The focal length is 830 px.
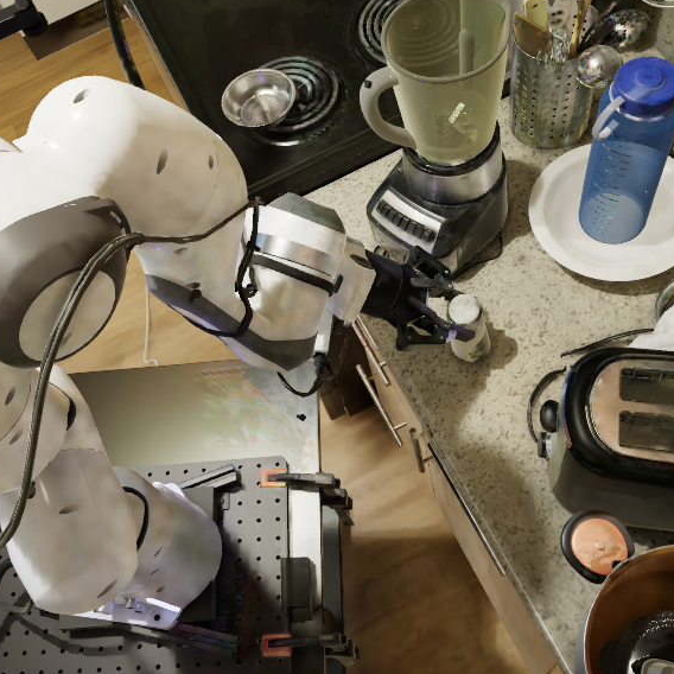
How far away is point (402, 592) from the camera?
1.879 meters

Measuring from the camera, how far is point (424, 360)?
112.8 cm

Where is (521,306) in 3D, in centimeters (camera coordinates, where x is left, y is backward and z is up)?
(-25.3, -114.1, 4.1)

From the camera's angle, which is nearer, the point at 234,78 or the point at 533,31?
the point at 533,31

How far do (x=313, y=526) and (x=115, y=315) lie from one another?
4.600 feet

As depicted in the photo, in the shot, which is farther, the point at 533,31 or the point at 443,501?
the point at 443,501

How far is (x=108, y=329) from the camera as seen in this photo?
2320mm

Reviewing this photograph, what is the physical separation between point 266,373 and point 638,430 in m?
0.537

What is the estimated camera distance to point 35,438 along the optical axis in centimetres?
45.9

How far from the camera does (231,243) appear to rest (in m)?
0.677

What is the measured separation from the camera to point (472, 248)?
116.6 cm

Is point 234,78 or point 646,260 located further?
point 234,78

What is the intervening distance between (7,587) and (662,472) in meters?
0.846

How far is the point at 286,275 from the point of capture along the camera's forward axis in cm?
82.9

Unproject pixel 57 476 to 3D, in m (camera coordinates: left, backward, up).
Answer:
(0.248, -0.730, -0.123)

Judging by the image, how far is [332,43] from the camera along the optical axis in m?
1.348

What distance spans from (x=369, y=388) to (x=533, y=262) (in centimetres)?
58.9

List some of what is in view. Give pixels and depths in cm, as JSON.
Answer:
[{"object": "blue water bottle", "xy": [627, 189], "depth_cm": 103.6}, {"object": "seasoning shaker", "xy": [478, 351], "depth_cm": 109.4}, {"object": "brown wooden spatula", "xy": [526, 31], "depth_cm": 103.3}]
